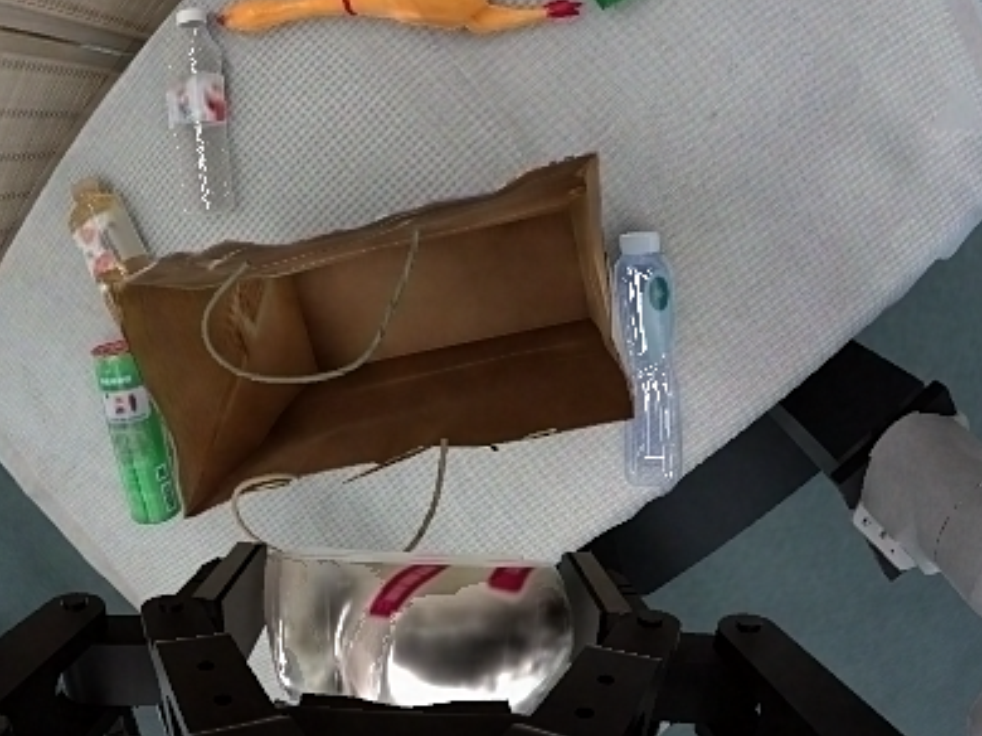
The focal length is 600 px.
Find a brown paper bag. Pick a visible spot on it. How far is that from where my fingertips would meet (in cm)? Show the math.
Where the fingertips would meet: at (413, 584), depth ≈ 14.4 cm
Brown paper bag: at (467, 273), depth ≈ 55.4 cm
Ahead = object depth - fingertip depth = 55.4 - 14.4 = 41.0 cm
Right of the fingertips ≈ 3.8 cm
Down from the fingertips ≈ -12.6 cm
Total distance = √(ahead² + right² + down²) = √(41.0² + 3.8² + (-12.6)²) = 43.1 cm
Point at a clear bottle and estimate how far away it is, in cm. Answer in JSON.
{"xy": [195, 114], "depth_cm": 49.6}
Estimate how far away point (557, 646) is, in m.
0.12
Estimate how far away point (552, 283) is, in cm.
54.5
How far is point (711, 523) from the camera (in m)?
1.20
